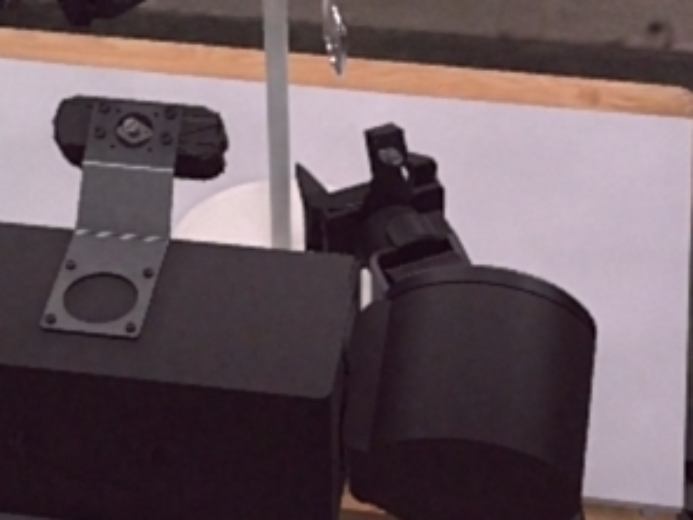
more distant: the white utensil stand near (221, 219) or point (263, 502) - the white utensil stand near (221, 219)
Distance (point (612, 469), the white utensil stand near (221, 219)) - 0.44 meters
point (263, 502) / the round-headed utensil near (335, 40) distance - 0.72 meters
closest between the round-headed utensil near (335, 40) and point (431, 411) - point (431, 411)
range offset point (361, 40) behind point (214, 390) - 2.11 meters
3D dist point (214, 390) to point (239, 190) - 0.91 meters
